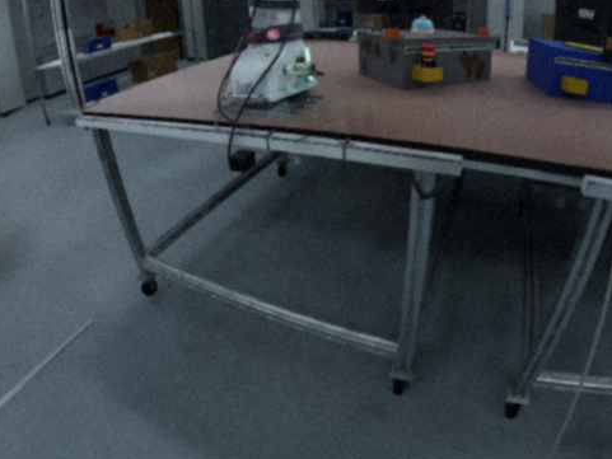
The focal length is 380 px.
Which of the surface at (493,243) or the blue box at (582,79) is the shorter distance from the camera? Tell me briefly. Going with the blue box at (582,79).
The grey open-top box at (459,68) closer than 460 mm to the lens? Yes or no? no
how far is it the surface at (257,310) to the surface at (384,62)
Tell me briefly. Best guess: 759 mm.
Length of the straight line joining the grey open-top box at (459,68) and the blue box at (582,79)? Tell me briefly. 320 mm
